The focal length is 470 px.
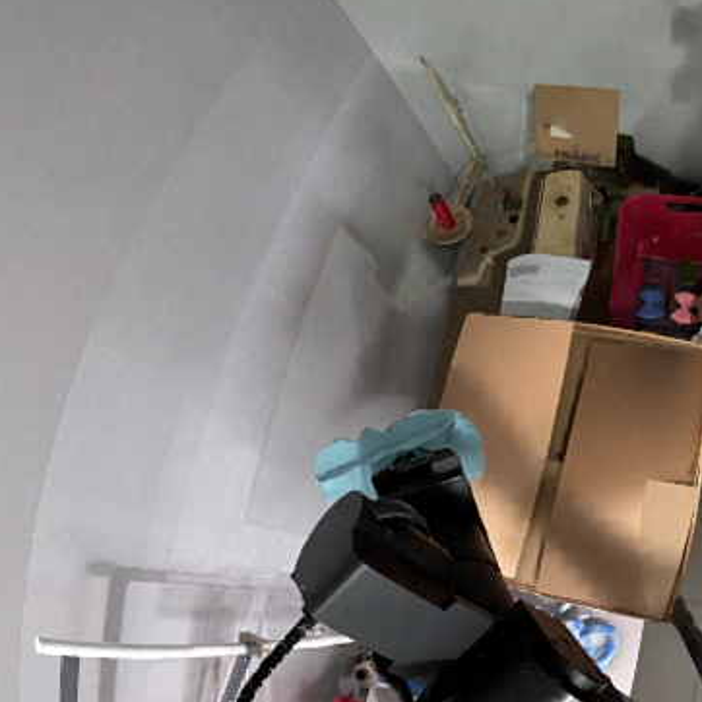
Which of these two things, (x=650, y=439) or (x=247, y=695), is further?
(x=650, y=439)

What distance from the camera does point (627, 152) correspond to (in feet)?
3.183

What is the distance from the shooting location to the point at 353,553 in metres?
0.179

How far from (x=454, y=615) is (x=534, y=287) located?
0.720 meters

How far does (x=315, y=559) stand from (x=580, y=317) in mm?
901

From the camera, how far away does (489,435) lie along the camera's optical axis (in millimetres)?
571

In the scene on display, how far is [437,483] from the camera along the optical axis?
299mm

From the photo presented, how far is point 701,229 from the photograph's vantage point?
29.72 inches

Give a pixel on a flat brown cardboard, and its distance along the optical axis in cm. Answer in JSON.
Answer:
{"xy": [565, 127], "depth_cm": 82.6}

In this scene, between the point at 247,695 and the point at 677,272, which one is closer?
the point at 247,695

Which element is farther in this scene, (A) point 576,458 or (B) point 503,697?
(A) point 576,458

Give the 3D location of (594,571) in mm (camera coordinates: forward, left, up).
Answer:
(433, -258, -247)

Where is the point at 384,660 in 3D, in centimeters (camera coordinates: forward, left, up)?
(18.8, -0.9, -14.3)

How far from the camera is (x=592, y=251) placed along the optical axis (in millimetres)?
953

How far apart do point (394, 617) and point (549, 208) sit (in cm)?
87.1

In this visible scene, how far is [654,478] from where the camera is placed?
441 millimetres

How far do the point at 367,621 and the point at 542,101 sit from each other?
979 millimetres

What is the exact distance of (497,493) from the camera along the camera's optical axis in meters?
0.535
